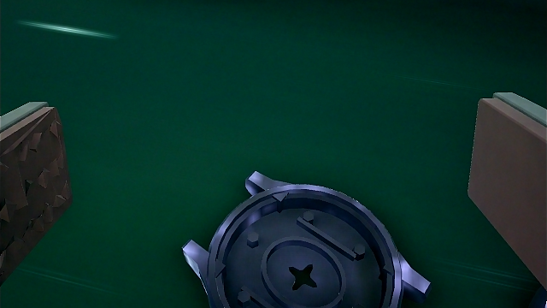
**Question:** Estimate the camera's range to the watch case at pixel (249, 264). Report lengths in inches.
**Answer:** Roughly 5.2 inches.

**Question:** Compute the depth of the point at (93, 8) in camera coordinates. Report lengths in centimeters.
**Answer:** Roughly 20.2 centimeters.

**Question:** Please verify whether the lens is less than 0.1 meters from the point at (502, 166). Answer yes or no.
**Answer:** Yes.

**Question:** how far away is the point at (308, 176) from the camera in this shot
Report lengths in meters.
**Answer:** Roughly 0.153 meters.

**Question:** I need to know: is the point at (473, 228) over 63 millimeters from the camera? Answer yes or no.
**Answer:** Yes.

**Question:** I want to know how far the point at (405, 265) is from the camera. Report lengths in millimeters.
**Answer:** Roughly 125 millimeters.

